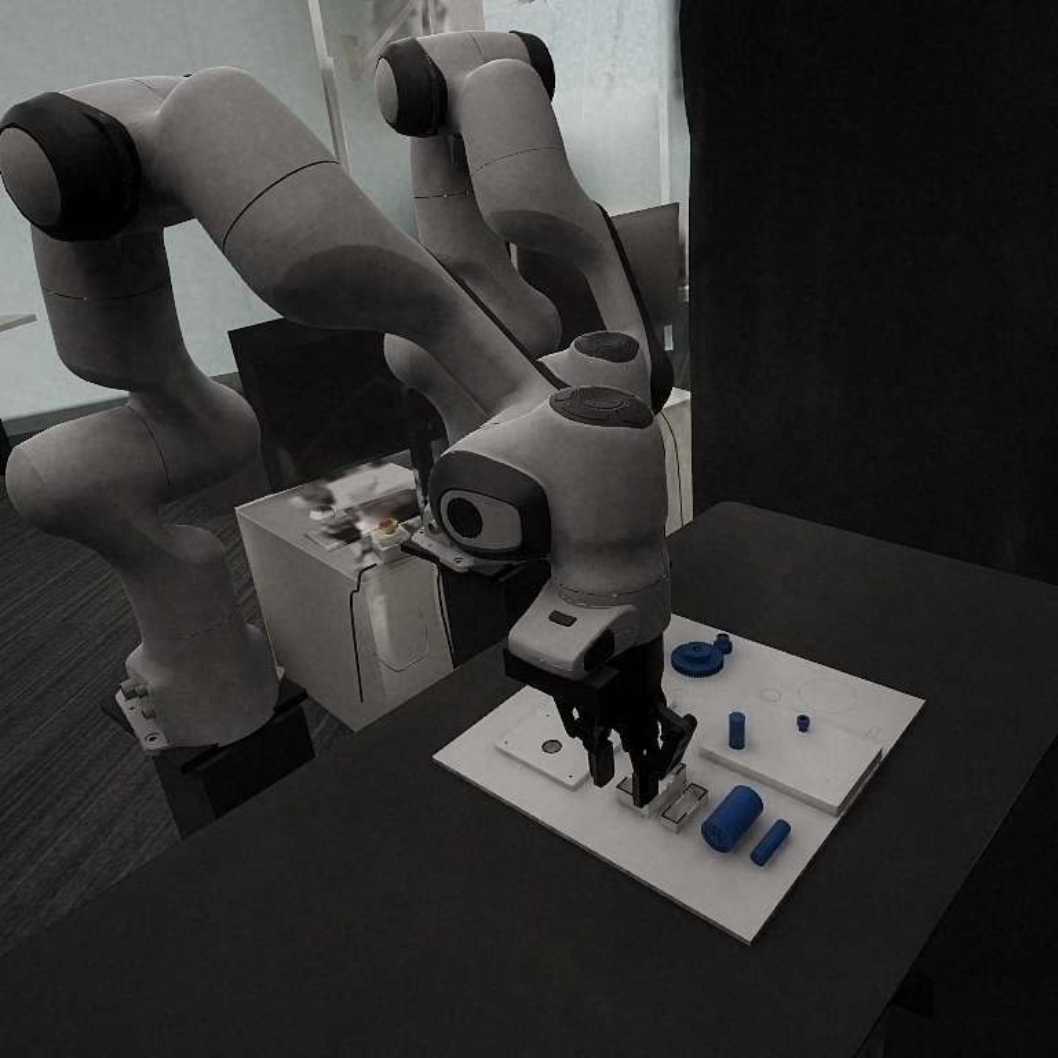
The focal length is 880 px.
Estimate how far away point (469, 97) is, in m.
0.955
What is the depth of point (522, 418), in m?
0.623
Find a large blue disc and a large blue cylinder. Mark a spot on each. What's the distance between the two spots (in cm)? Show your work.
Large blue disc: at (706, 657), depth ≈ 104.4 cm
Large blue cylinder: at (736, 818), depth ≈ 79.7 cm
Difference across the image ≈ 11.2 cm
Depth difference = 104.4 - 79.7 = 24.7 cm
Distance = sqrt(difference across the image^2 + depth difference^2) = sqrt(11.2^2 + 24.7^2) = 27.1 cm
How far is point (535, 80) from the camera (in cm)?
95.2
